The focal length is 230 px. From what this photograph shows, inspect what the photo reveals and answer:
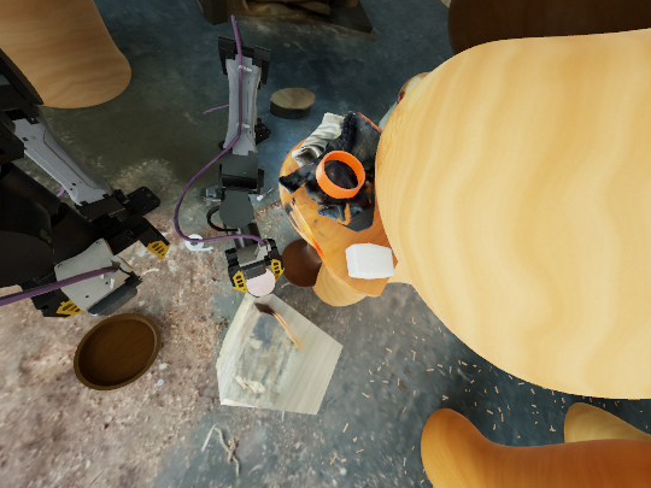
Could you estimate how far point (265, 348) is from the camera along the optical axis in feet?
1.65

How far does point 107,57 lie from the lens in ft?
2.18

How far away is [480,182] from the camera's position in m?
0.18

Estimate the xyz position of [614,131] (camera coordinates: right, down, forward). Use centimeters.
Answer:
(20.8, -8.2, 15.7)

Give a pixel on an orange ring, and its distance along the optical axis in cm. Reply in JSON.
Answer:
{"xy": [336, 192], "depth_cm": 29.2}

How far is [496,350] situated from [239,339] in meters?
0.48

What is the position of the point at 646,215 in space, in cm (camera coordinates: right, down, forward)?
(21.9, -2.1, 15.4)

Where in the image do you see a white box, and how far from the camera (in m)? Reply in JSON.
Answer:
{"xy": [374, 265], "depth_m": 0.298}

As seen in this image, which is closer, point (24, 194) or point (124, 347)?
point (24, 194)

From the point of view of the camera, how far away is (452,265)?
212 millimetres

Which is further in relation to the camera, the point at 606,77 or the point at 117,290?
the point at 117,290

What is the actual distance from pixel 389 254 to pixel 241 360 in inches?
15.00

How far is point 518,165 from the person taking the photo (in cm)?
17.0

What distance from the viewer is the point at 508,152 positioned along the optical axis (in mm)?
173

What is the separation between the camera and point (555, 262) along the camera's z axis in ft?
0.55

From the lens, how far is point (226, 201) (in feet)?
1.24

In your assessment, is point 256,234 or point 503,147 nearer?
point 503,147

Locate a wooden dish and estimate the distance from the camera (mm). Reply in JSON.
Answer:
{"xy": [109, 352], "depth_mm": 563}

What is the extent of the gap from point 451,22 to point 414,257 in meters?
0.58

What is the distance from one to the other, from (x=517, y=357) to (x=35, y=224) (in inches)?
17.43
